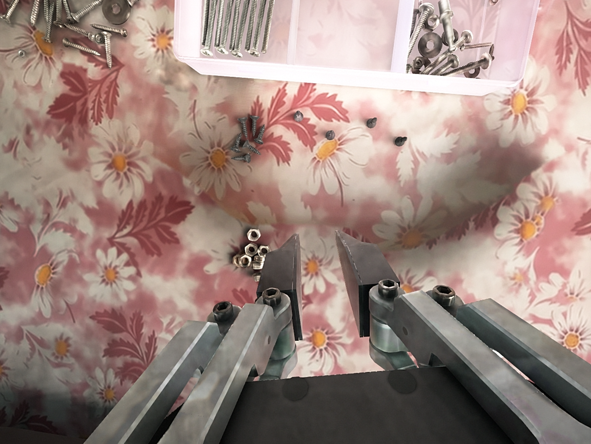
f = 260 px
Range to pixel x=401, y=263? Measure in centimetres. Number only.
23.3
What's the distance between pixel x=401, y=263 and the bolt at x=241, y=29? Measure in centimetres. Number only.
23.4
Need depth of the bolt at x=241, y=29 from the camera. Measure in centimetres. Number only.
20.6
Please report the distance between the lens and pixel x=301, y=226. Measure in centimetres. Number only.
23.2
At what distance from the camera does pixel x=135, y=142 appear? Measure in centimetres. Number only.
22.8
I'm wondering how far pixel x=301, y=226 is from pixel x=377, y=102. Measure in centimetres. Number only.
12.2
depth of pixel x=377, y=102
Measure in centimetres. Number only.
21.8
